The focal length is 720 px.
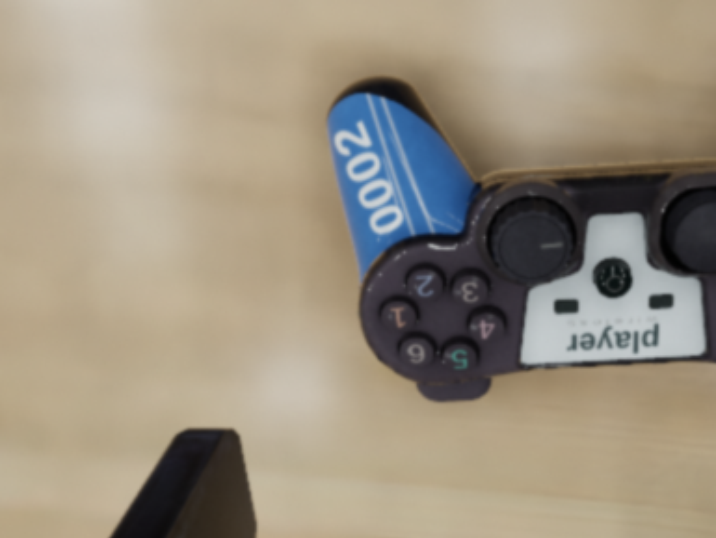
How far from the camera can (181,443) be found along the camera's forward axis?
0.095 metres

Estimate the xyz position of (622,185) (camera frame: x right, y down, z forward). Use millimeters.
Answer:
(66, -21, 171)

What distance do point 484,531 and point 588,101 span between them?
16.7 cm

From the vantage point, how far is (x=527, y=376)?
0.246m

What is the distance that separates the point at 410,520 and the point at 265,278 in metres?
0.110

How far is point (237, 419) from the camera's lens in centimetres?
27.2

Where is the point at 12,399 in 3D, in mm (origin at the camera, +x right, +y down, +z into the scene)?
(-121, 47, 283)

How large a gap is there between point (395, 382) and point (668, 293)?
0.350 feet

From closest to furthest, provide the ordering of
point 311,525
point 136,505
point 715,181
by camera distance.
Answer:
point 136,505 < point 715,181 < point 311,525

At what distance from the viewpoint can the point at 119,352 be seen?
0.269 m

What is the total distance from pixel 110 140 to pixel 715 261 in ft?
0.600

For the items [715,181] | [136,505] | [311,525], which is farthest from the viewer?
[311,525]

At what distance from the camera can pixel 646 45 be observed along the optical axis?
0.202 m

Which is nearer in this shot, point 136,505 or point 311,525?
point 136,505

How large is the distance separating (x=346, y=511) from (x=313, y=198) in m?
0.124

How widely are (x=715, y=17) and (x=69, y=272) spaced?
22.0 centimetres

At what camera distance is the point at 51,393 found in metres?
0.280

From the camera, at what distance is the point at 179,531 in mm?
83

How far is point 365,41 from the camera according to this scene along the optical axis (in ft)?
0.710

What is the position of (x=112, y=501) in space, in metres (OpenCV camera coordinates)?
(-0.091, 0.089, 0.294)

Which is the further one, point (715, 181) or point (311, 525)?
point (311, 525)

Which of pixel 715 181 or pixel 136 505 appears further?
pixel 715 181

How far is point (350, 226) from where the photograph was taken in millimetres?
201
